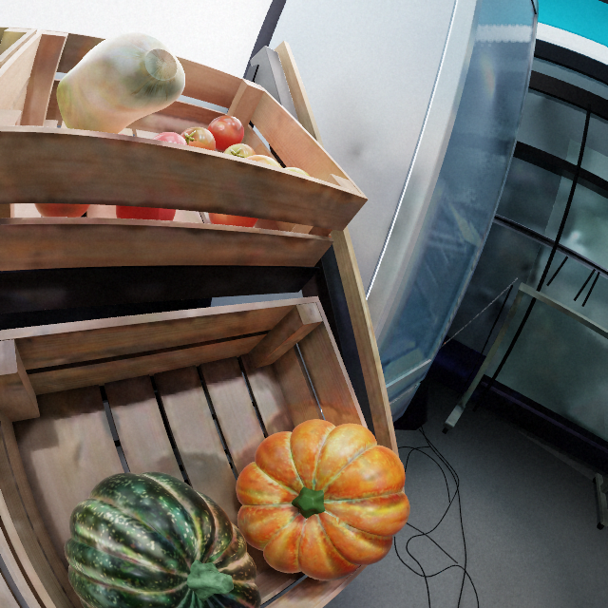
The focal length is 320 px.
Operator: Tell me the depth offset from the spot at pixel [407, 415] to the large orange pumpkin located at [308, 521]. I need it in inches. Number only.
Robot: -40.1
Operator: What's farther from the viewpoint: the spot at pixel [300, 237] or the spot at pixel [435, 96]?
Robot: spot at pixel [435, 96]
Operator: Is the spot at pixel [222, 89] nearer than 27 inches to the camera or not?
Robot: yes
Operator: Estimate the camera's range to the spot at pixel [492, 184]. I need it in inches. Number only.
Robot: 31.9
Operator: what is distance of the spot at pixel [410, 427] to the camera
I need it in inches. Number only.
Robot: 51.3
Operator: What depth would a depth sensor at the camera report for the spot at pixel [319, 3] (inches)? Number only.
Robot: 24.1
